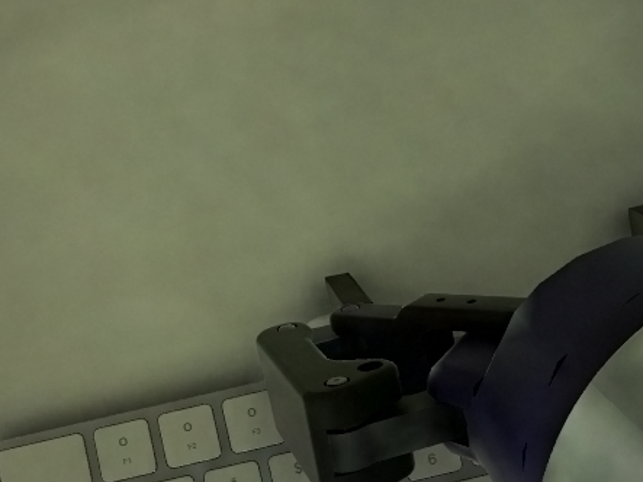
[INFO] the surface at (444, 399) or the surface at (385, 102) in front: surface at (444, 399)
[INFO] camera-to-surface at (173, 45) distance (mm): 385
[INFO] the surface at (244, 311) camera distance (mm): 368
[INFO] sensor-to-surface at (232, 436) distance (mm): 350
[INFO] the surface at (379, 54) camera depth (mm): 387
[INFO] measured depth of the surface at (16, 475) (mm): 344
